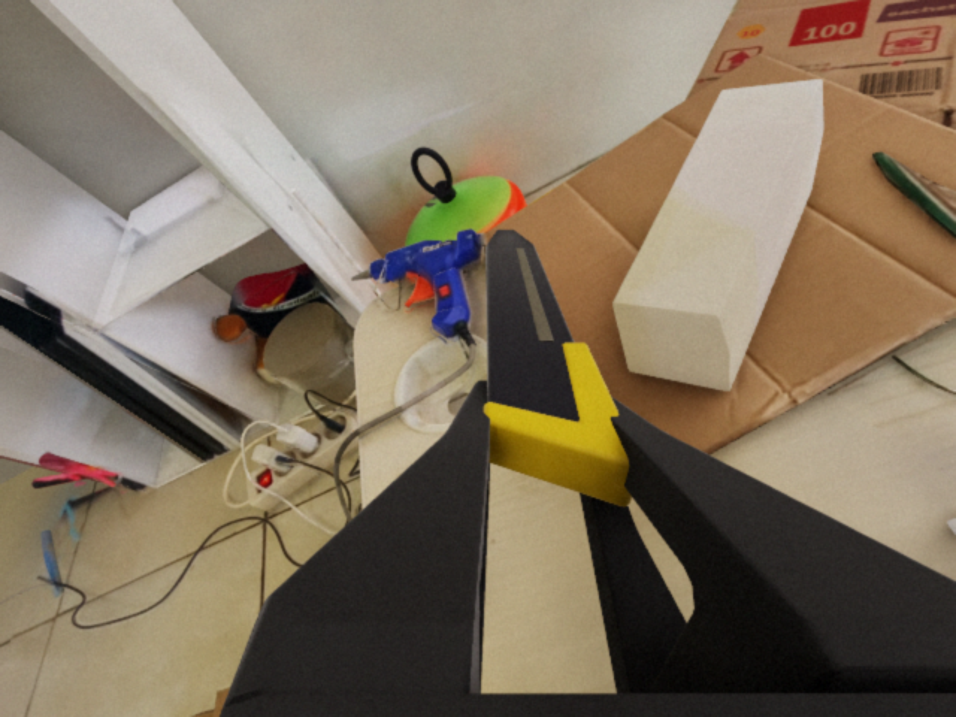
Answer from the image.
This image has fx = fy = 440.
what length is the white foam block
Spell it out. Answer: one hundred sixty-six millimetres
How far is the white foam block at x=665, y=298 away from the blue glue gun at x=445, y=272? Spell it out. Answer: one hundred ninety millimetres
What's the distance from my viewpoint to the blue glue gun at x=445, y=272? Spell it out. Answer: three hundred fifty millimetres
